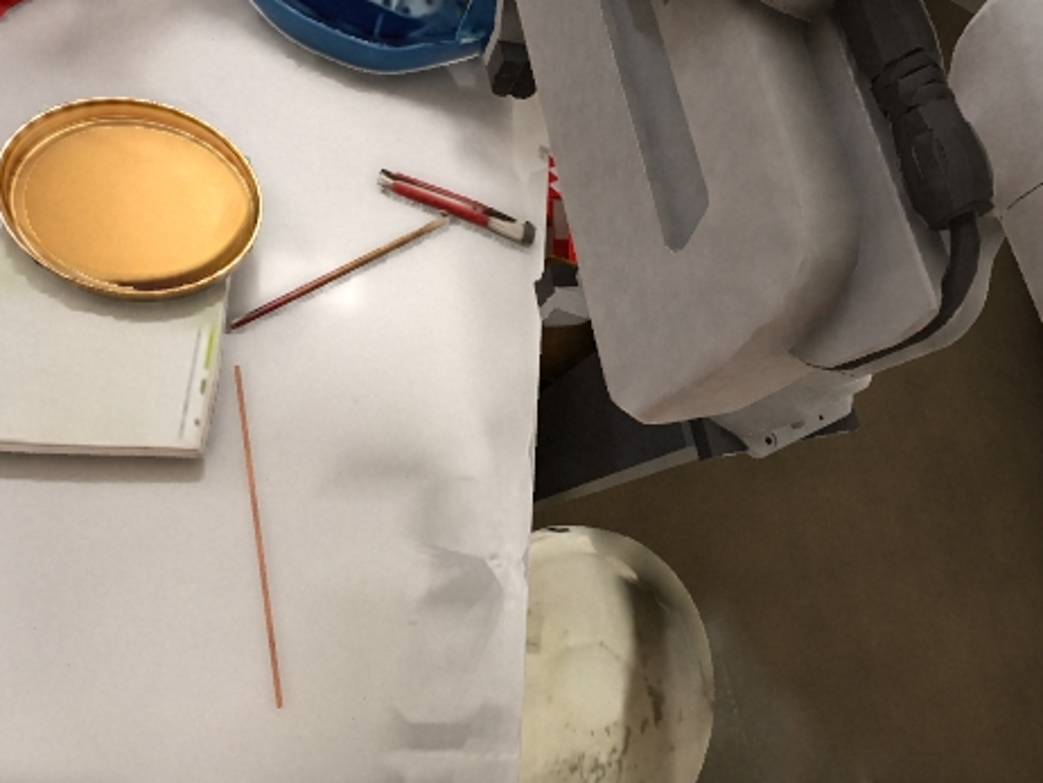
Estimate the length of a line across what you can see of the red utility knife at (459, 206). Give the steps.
Physical span: about 14.2 cm
Opposite edges: (379, 174), (534, 237)
Span in pixels = sqrt((534 - 379)^2 + (237 - 174)^2) = 167 px
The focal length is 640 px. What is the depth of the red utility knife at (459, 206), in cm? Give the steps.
Depth = focal length * physical span / span in pixels = 640 * 14.2 / 167 = 54.4 cm
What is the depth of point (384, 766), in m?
0.417
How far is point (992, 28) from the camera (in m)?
0.352
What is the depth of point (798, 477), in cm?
187.6
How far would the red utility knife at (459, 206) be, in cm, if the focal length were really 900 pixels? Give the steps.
Depth = focal length * physical span / span in pixels = 900 * 14.2 / 167 = 76.5 cm
